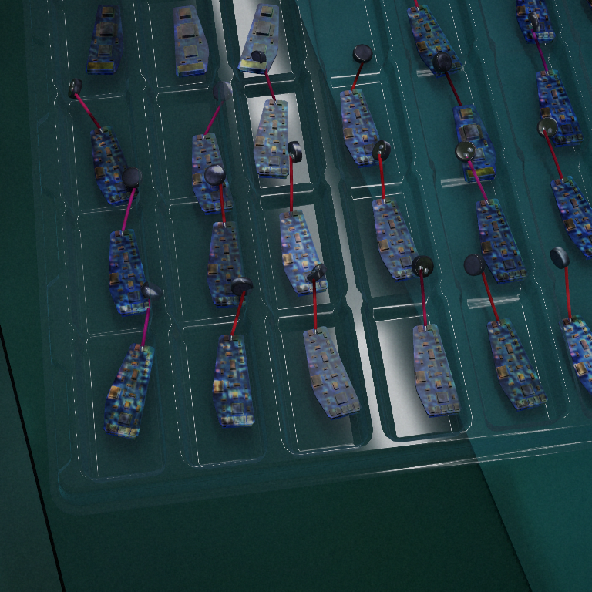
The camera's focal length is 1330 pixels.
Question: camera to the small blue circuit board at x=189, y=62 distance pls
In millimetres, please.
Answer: 437 millimeters

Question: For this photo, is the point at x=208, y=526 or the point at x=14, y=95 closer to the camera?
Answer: the point at x=208, y=526

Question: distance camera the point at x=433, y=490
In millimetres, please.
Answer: 376 millimeters

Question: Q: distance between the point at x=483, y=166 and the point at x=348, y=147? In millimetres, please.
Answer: 43 millimeters

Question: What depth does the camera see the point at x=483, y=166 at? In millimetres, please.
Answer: 419 millimeters

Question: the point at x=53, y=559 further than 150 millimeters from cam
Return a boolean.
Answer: true

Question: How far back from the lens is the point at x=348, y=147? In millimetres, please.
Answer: 421 millimeters

